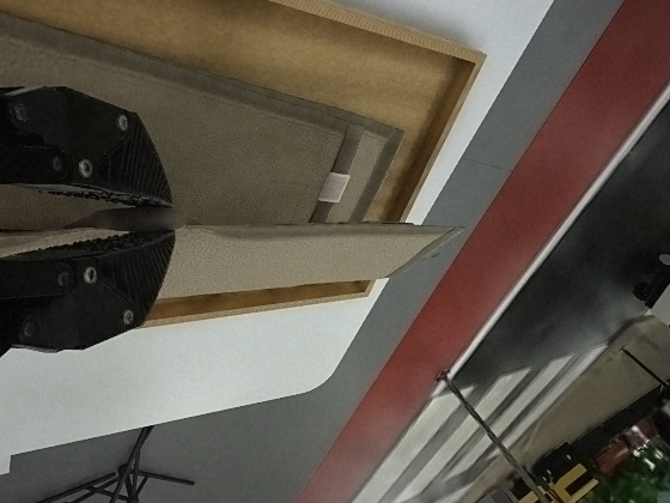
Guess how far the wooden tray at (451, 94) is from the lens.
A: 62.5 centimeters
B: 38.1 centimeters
B
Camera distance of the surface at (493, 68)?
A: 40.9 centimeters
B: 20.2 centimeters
A
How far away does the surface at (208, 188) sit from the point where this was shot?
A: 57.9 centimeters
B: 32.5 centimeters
B
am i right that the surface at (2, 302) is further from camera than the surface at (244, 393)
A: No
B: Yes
A
